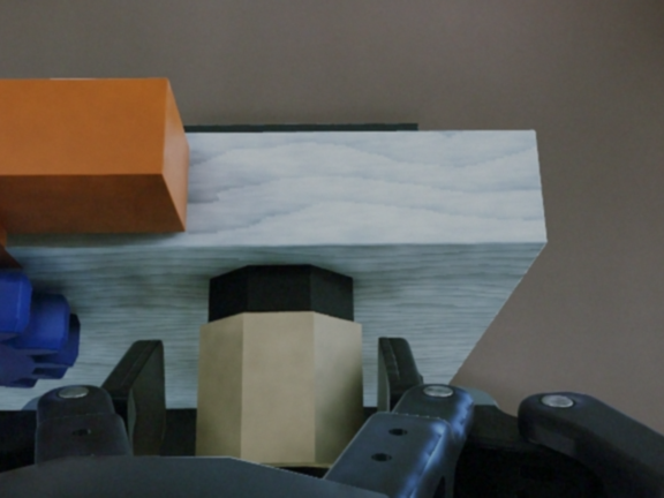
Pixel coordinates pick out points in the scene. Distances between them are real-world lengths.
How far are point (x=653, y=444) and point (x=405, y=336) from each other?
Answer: The distance of point (x=653, y=444) from point (x=405, y=336) is about 11.2 centimeters.
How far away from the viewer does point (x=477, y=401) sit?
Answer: Relative to the camera, point (x=477, y=401) sits at a depth of 15.4 centimeters.
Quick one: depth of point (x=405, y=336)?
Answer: Point (x=405, y=336) has a depth from the camera of 23.0 centimeters.
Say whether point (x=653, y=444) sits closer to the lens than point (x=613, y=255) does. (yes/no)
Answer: yes
